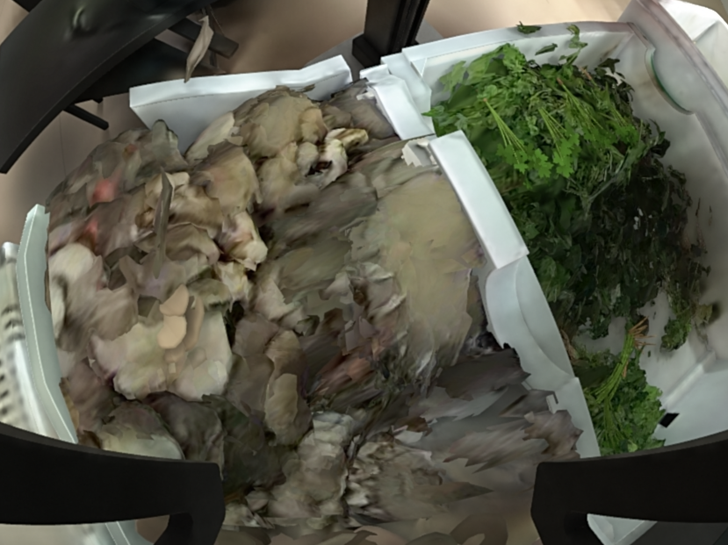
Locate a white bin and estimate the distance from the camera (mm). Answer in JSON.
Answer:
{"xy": [673, 60], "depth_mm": 262}

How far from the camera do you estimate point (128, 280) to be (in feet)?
0.56

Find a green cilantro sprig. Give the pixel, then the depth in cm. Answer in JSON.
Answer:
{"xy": [596, 138], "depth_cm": 30.4}

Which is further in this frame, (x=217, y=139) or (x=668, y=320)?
(x=668, y=320)

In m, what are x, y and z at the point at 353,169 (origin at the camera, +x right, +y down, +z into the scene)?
(-0.008, -0.079, 0.249)

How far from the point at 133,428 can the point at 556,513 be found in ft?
0.71

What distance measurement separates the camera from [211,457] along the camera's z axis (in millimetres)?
173

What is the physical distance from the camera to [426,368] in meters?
0.22

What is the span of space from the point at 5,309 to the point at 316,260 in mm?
327

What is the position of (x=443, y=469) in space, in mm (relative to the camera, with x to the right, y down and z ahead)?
(69, 176, 255)

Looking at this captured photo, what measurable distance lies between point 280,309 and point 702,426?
1.804 ft

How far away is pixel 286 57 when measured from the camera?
1.06 m

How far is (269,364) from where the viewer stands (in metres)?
0.21

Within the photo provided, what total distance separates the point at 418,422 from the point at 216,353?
0.18m

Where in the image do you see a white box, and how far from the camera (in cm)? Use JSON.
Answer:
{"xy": [499, 242], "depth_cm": 19.6}

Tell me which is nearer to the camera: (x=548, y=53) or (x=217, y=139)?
(x=217, y=139)

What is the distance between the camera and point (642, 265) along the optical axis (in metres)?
0.37

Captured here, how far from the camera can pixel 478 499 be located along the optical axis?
229 millimetres

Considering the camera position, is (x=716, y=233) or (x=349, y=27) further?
(x=349, y=27)

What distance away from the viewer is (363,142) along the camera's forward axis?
26.8cm
